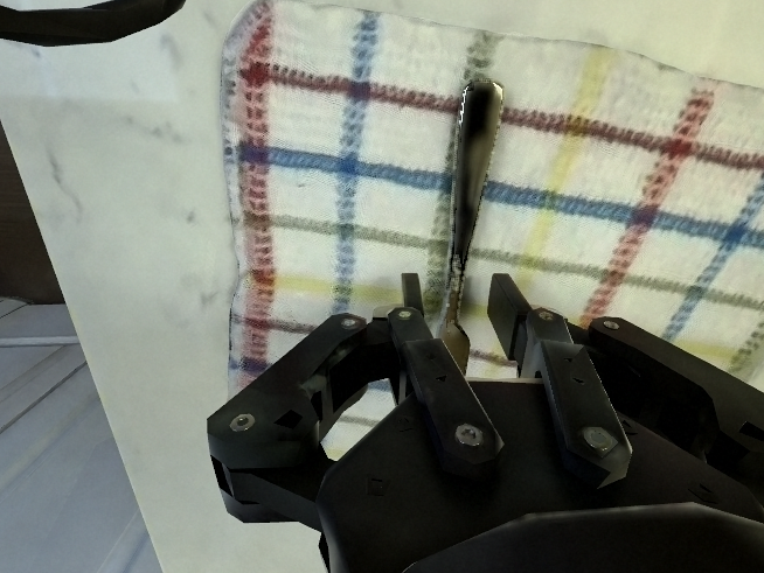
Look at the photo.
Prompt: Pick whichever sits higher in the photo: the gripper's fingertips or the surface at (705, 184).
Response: In the photo, the surface at (705, 184) appears higher than the gripper's fingertips.

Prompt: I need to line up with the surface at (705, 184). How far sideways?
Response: From here, 11 centimetres right.

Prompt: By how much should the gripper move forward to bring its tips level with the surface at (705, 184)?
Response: 1 centimetre.

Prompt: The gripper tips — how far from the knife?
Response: 5 centimetres, roughly.

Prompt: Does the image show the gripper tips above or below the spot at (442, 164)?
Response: The gripper tips appear below the spot at (442, 164) in the image.

